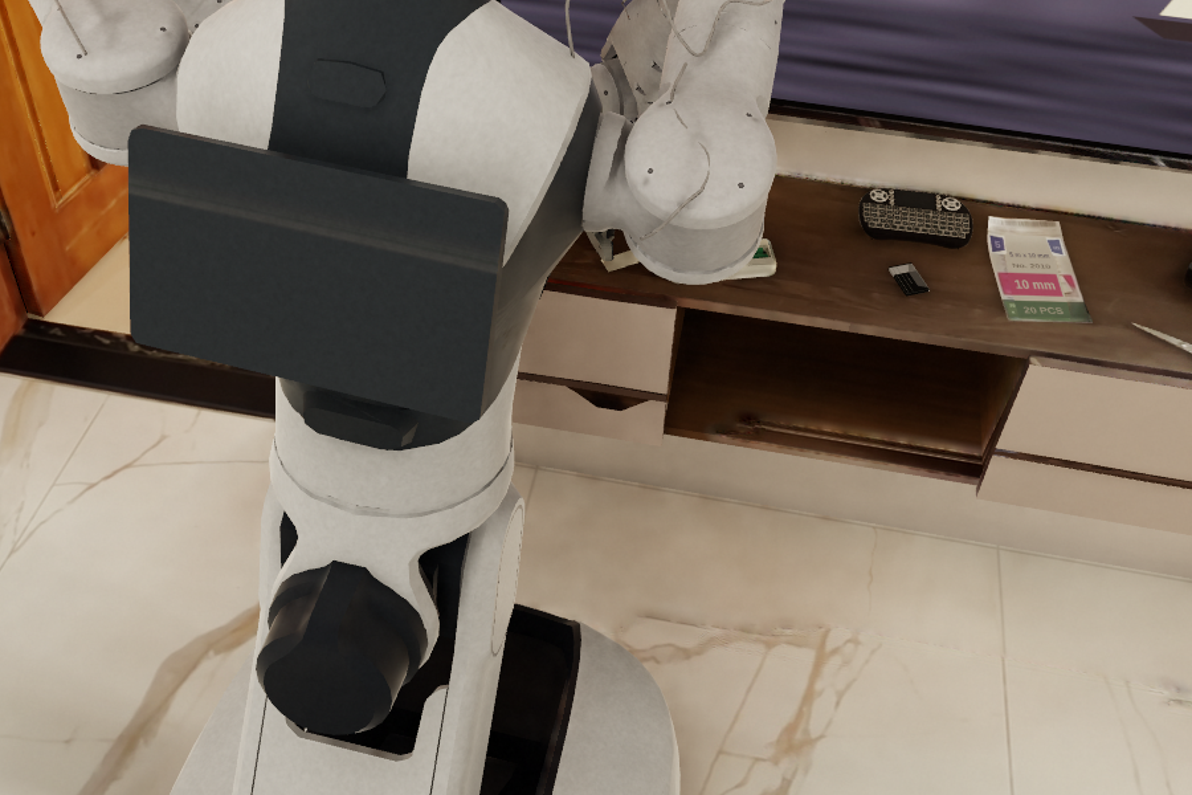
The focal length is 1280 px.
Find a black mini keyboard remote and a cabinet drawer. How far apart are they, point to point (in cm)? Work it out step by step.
Black mini keyboard remote: at (893, 221), depth ≈ 168.3 cm
Cabinet drawer: at (1175, 461), depth ≈ 159.2 cm
Gap across the image ≈ 44.3 cm
Depth gap = 168.3 - 159.2 = 9.1 cm
Total distance = sqrt(gap across the image^2 + depth gap^2) = sqrt(44.3^2 + 9.1^2) = 45.2 cm
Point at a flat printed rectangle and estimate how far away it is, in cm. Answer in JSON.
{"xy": [1036, 288], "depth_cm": 162.1}
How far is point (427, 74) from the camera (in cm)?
89.0
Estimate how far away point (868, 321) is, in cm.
157.6
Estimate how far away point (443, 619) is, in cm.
123.1
